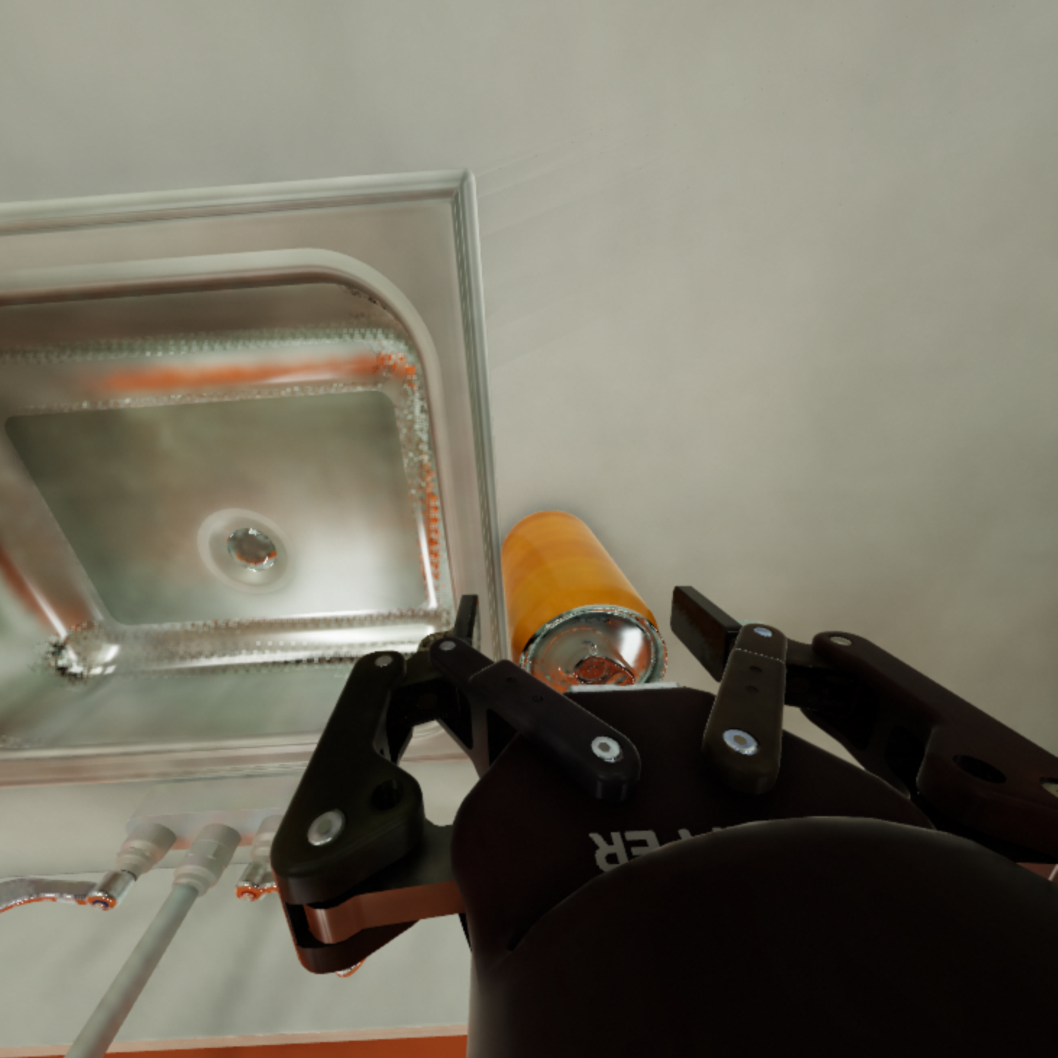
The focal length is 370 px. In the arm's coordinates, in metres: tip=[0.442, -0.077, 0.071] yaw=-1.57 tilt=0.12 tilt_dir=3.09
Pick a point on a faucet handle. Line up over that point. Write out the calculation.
Faucet handle: at (13, 895)
Going straight down, the gripper lands at: (553, 553)
Error right in the image ≈ -0.372 m
Error up in the image ≈ -0.215 m
Image right, in the arm's axes = (cos(yaw), sin(yaw)) = (cos(-1.57), sin(-1.57)) = (0.001, -1.000)
Image up, in the arm's axes = (-sin(yaw), cos(yaw)) = (1.000, 0.001)
Move = error right · image right + error up · image up = -0.372 · (0.001, -1.000) + (-0.215) · (1.000, 0.001) = (-0.215, 0.372) m
New position = tip + move = (0.442, -0.077) + (-0.215, 0.372) = (0.227, 0.295) m
Distance to move = √((-0.215)² + 0.372²) = 0.430 m
Lined up before moving (within 0.02 m)? 0.430 ≥ 0.02, so no
